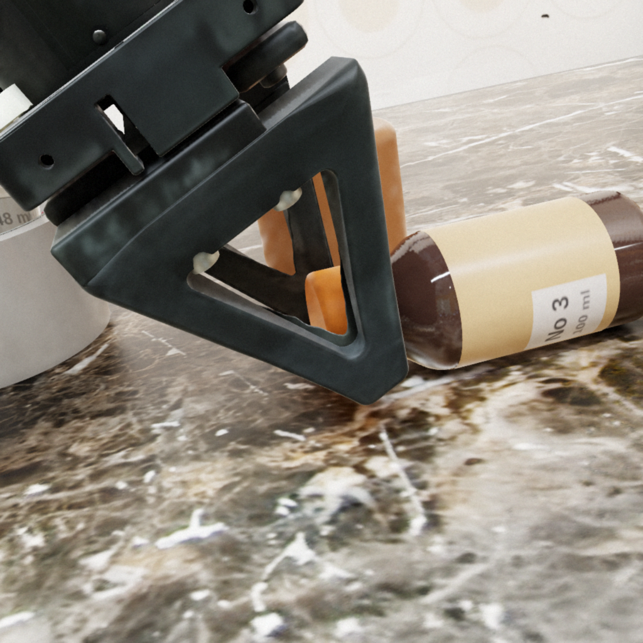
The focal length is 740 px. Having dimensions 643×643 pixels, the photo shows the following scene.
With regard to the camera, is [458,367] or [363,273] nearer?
[363,273]

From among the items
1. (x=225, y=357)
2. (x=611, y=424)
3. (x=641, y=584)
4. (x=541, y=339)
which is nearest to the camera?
(x=641, y=584)

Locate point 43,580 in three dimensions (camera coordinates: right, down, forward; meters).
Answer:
(-0.063, 0.059, 0.167)

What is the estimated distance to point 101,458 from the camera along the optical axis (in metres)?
0.21

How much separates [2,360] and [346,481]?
0.469 feet

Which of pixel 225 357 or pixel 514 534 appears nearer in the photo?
pixel 514 534

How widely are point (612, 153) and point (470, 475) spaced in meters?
0.30

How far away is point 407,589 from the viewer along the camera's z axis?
14.8 cm

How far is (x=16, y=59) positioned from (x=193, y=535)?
0.362 feet

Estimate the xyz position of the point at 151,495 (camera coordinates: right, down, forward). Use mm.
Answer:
(-44, 45, 191)

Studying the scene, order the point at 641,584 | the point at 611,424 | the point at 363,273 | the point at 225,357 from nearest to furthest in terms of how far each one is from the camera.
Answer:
the point at 641,584
the point at 363,273
the point at 611,424
the point at 225,357

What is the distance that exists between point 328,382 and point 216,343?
0.03m

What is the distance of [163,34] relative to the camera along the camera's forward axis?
12.7 centimetres

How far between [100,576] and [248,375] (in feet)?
0.29

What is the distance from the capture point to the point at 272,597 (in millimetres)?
152

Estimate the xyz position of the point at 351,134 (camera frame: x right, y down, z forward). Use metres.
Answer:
(0.006, -0.036, 0.143)

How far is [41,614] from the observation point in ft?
0.52

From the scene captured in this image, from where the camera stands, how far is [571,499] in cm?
16.4

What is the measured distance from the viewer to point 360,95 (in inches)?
5.48

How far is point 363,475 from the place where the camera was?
18.4 centimetres

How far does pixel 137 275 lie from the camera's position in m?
0.14

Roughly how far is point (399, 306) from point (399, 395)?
28mm

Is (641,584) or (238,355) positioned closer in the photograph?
(641,584)
